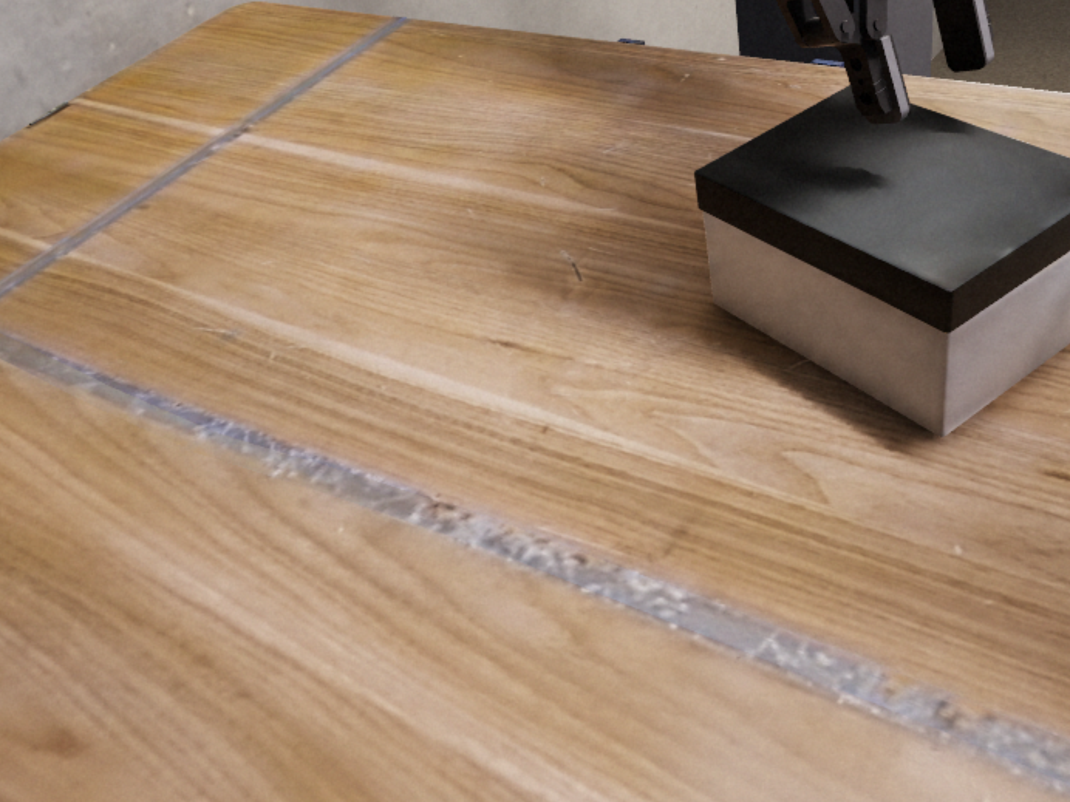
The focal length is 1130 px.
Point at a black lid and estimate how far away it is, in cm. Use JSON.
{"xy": [930, 231], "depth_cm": 49.4}
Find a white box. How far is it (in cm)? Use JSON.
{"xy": [851, 334], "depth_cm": 53.2}
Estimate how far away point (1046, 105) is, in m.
0.71
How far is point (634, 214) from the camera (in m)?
0.70
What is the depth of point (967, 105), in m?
0.73
